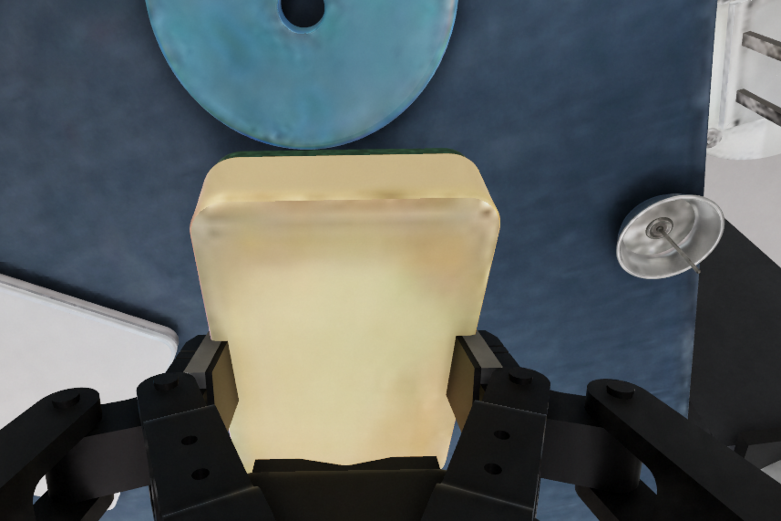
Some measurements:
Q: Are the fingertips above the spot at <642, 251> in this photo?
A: No.
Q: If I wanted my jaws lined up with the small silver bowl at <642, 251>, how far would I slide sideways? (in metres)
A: Just about 0.151 m right.
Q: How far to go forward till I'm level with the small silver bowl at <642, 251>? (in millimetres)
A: 105 mm ahead.
